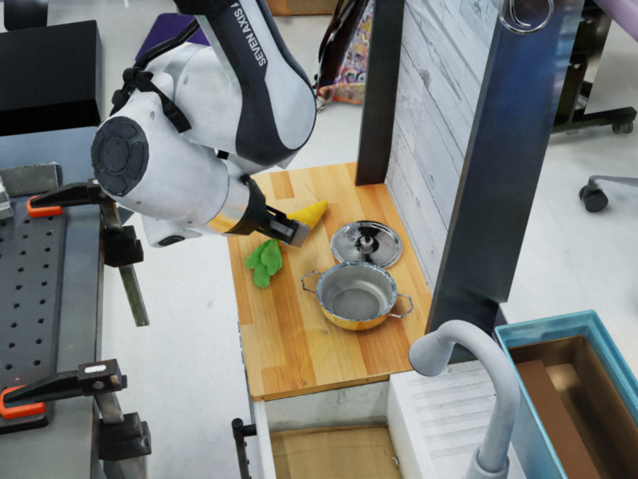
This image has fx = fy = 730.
Prompt: Along the camera's viewing axis, how much farther is the silver pot lid @ [354, 246] than the grey tap @ [431, 346]?
Response: Roughly 32.6 centimetres.

Prompt: Along the camera's viewing axis, how much farther is the toy carrot @ [269, 256] than the spot at pixel [520, 206]?
Response: Roughly 26.6 centimetres.

Prompt: Along the camera's viewing axis, how much farther is the spot at pixel [624, 170] than the spot at pixel [404, 403]?
Response: Roughly 121.5 centimetres.

Prompt: Along the camera's viewing axis, how much farther is the office chair @ [593, 187] than the spot at pixel [63, 377]?
Response: Roughly 122.1 centimetres.

Prompt: Along the camera's viewing axis, how much farther is the spot at pixel [626, 277] than the spot at pixel [351, 262]?
Response: Roughly 80.6 centimetres.

Prompt: What's the depth of the spot at pixel [618, 193] in this frame?
Response: The camera is 196.0 centimetres from the spot at pixel [618, 193].

